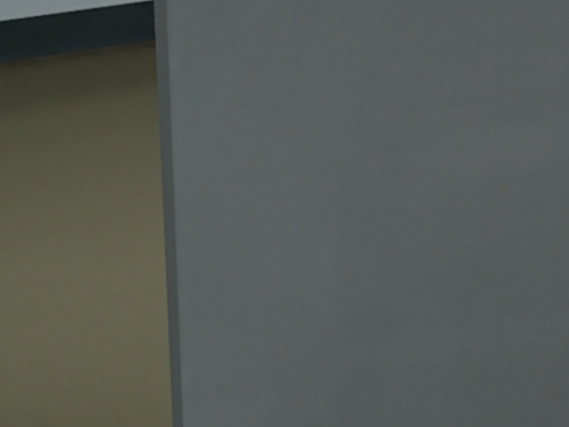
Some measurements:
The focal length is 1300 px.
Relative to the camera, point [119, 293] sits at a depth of 197.0 centimeters.
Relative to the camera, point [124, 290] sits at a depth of 197.8 centimeters.
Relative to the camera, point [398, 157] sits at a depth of 24.8 centimeters.
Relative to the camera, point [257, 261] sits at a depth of 25.2 centimeters.
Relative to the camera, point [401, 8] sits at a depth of 23.1 centimeters.
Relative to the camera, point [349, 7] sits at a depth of 22.8 centimeters.
